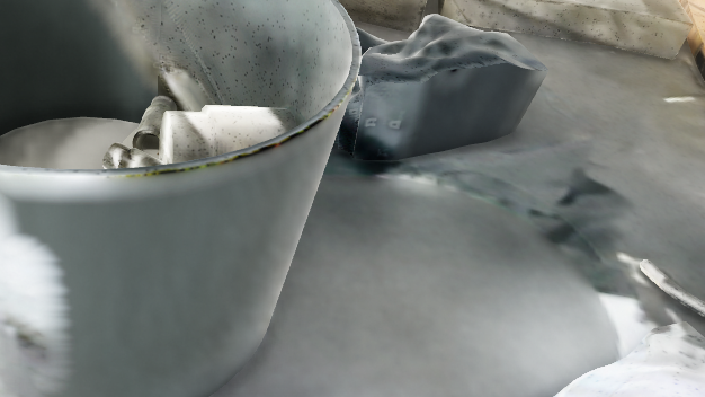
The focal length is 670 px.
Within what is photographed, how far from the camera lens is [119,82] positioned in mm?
313

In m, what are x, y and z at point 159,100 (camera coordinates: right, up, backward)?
(-0.090, 0.045, -0.311)

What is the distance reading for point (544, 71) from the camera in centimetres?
42.2

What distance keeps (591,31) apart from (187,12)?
402 mm

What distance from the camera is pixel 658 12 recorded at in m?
0.57

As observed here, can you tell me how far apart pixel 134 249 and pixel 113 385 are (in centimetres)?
7.2

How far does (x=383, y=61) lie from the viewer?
0.37 m

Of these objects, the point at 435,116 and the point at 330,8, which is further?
the point at 435,116

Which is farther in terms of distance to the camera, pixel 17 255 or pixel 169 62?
pixel 169 62

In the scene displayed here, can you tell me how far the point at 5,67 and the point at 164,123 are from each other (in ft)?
0.27

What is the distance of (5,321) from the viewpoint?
194 millimetres

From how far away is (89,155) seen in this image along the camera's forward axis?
27.3cm

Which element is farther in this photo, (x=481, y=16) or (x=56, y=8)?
(x=481, y=16)

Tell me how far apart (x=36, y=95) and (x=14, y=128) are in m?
0.02

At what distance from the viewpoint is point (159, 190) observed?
164mm

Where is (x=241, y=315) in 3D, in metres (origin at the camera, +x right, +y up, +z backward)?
(-0.039, -0.041, -0.238)

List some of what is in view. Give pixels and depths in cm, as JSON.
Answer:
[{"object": "dark grey crumpled block", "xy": [447, 94], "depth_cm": 38.6}]

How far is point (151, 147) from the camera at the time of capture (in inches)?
11.31
